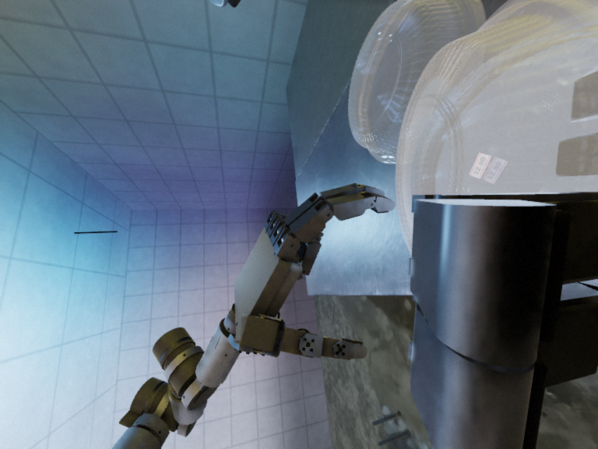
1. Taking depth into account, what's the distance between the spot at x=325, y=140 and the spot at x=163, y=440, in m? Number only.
0.824
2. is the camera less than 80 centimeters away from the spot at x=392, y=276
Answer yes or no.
yes
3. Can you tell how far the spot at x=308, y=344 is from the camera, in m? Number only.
0.272
